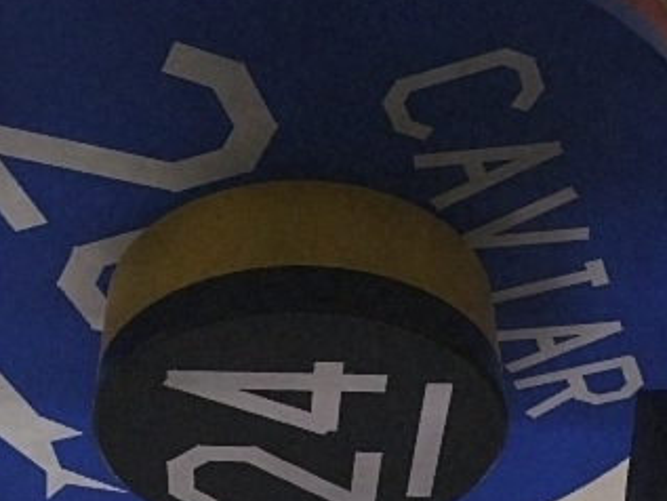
(1) What depth does the camera see pixel (17, 342) at (centimeters)? Just the number.
Solution: 17.3
(2) Does the camera see the small tin near (276, 308) from a shorter distance than pixel (569, 281)? Yes or no?
Solution: yes
(3) dist pixel (348, 358) to pixel (276, 462) (centimeters)? Just the number.
Solution: 2.2
(4) camera to pixel (152, 417) distance pls
Use centimeters. Just the number.
Solution: 15.2
(5) farther from camera: pixel (276, 462) or pixel (247, 314)?
Solution: pixel (276, 462)
(6) How far back from the lens is pixel (348, 358) (centimeters)? Just the number.
Solution: 14.4
(7) How much is the distance from pixel (55, 51) to the small tin near (276, 308) (centimeters)? Just the number.
Solution: 3.6
(8) Could you tell me how far apart pixel (152, 417) and pixel (17, 342) really are (centimeters)? Just the number.
Solution: 3.1
